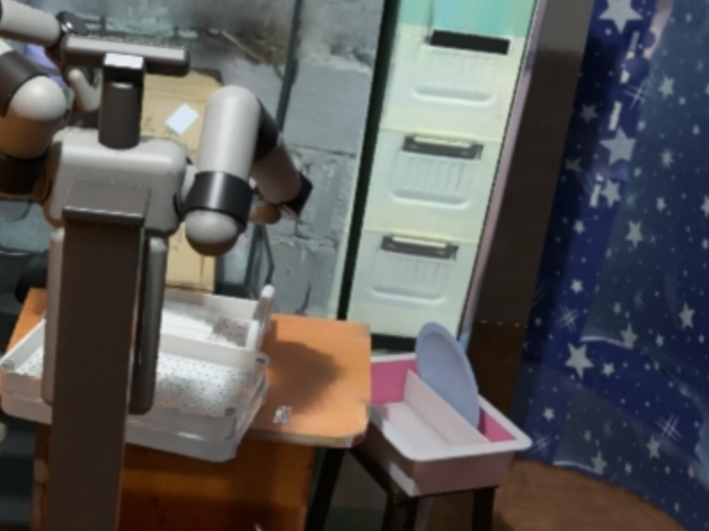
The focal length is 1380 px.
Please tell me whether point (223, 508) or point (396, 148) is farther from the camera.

point (396, 148)

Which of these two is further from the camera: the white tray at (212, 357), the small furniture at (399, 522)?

the small furniture

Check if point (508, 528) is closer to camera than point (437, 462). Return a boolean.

false

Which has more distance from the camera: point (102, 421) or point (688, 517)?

point (688, 517)

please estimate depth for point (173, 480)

2.44 metres

